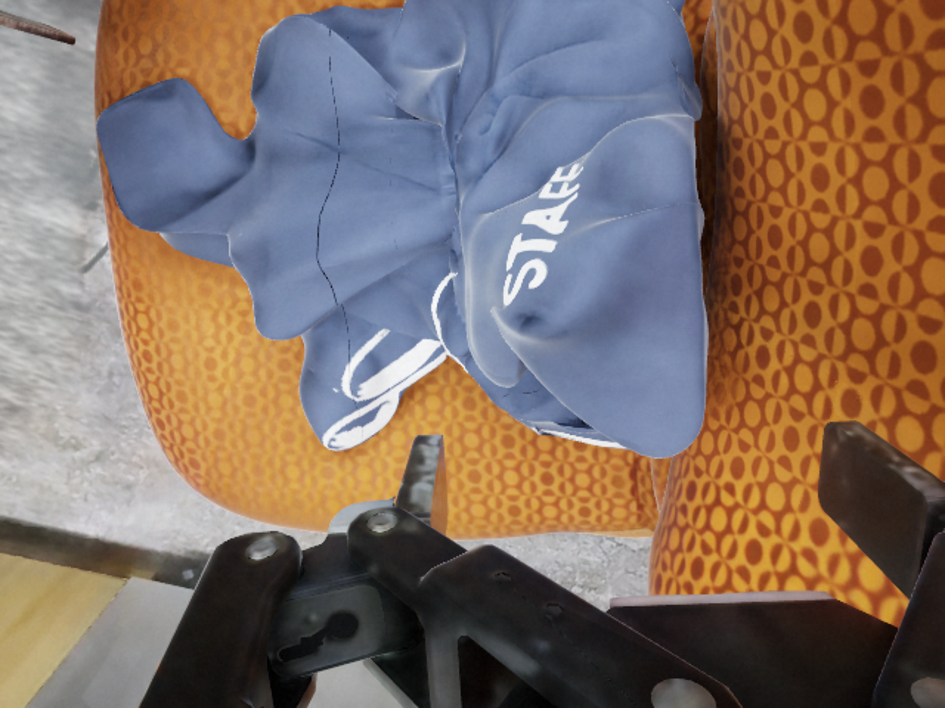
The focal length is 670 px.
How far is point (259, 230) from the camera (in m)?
0.439
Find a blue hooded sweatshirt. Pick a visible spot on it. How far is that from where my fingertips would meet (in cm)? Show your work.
Where the fingertips would meet: at (618, 441), depth ≈ 16.8 cm
Blue hooded sweatshirt: at (488, 126), depth ≈ 37.0 cm
Ahead = object depth - fingertip depth = 37.0 - 16.8 = 20.2 cm
Right of the fingertips ≈ -2.8 cm
Down from the fingertips ≈ -14.8 cm
Straight-line distance = √(ahead² + right² + down²) = √(20.2² + (-2.8)² + (-14.8)²) = 25.2 cm
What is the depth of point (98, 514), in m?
1.171
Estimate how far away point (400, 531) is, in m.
0.107
